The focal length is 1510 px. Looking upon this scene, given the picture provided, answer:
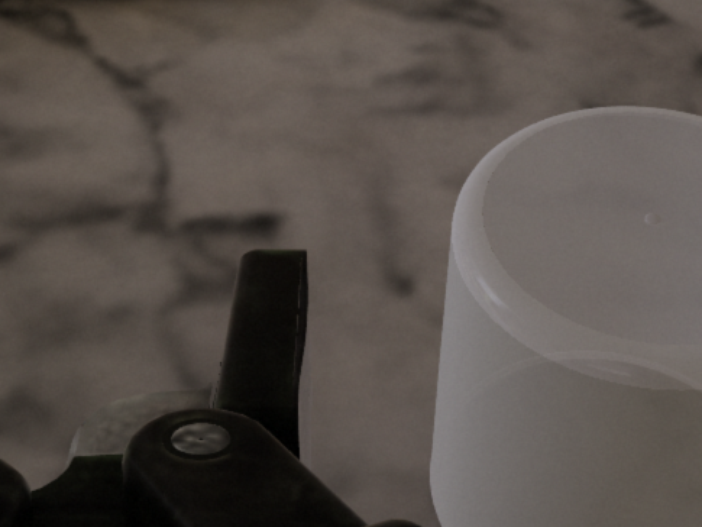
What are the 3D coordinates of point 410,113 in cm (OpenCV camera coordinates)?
(1.0, -2.6, 25.8)

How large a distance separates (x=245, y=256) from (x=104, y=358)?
2.78 inches

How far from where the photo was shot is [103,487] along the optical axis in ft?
0.395

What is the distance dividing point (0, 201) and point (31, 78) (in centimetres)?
3.2

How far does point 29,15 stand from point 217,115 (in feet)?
0.153

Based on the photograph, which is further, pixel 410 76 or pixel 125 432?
pixel 410 76

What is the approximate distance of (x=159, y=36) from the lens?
0.274 metres

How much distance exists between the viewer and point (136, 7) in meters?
0.280

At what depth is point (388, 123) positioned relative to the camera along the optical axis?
0.256 m

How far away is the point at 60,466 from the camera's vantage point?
0.672 feet

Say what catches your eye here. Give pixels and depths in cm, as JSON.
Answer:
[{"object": "white scooper", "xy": [663, 287], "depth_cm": 16.1}]

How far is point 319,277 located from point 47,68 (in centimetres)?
7.1

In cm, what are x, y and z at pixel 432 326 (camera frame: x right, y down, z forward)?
(1.2, 0.9, 22.3)

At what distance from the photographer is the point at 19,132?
254 mm

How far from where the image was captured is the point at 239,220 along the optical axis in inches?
9.41

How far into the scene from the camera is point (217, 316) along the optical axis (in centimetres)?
22.4

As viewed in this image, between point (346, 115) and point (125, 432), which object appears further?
point (346, 115)
